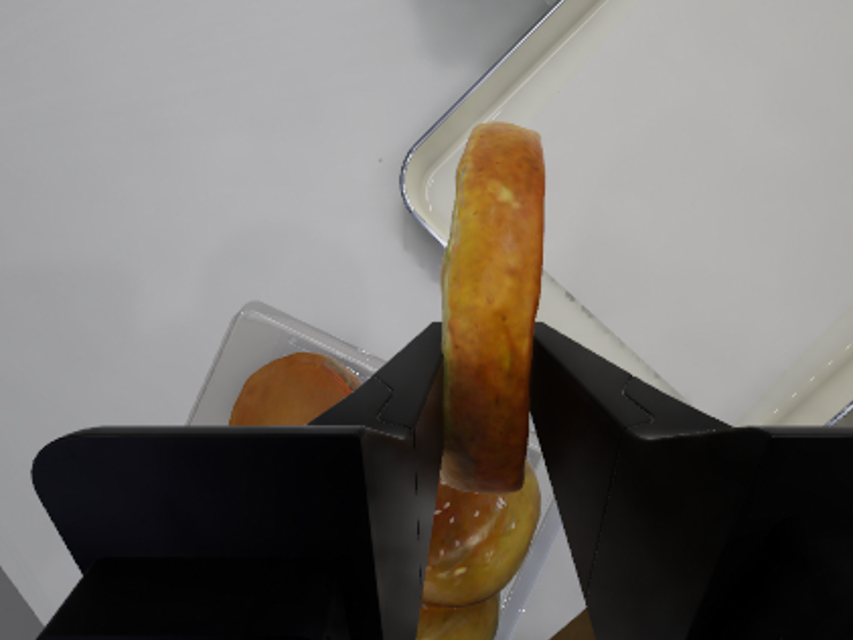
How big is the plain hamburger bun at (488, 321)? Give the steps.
Real size ≈ 8.1 cm
Endpoints: (479, 493), (499, 121)
Size in pixels = √((499 - 479)² + (493 - 121)²) = 373 px
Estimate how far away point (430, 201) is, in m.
0.283
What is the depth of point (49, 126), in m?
0.318
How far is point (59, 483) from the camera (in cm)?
4.0
